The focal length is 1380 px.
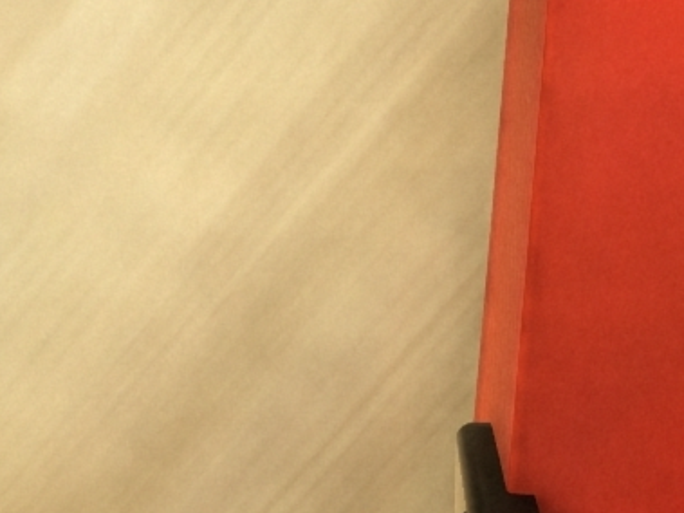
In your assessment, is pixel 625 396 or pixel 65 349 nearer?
pixel 625 396

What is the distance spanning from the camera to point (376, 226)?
22.7cm

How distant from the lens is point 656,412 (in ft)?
0.452

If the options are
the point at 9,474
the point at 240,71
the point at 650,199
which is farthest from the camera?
the point at 9,474

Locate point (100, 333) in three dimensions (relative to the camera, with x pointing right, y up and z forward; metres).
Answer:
(-0.041, -0.013, 0.235)

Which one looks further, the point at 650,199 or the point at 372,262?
the point at 372,262

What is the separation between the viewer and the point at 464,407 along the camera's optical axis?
0.773 feet

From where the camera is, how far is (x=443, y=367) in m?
0.234

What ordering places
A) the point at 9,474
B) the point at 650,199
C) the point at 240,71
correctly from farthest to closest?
the point at 9,474
the point at 240,71
the point at 650,199

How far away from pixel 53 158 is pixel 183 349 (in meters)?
0.039

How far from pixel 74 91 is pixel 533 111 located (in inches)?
4.27

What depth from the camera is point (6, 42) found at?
22.2 cm

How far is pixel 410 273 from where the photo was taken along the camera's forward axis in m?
0.229

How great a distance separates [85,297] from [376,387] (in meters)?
0.051

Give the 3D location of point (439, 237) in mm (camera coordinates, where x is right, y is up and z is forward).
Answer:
(16, 3, 227)

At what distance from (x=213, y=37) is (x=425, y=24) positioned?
0.110 ft

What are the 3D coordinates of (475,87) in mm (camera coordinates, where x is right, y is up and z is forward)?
(21, 27, 220)

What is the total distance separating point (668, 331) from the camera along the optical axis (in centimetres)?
13.5

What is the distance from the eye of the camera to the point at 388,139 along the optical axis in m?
0.223

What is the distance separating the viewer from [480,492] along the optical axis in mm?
141

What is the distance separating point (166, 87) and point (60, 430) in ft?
0.208

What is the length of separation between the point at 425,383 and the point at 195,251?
45 millimetres
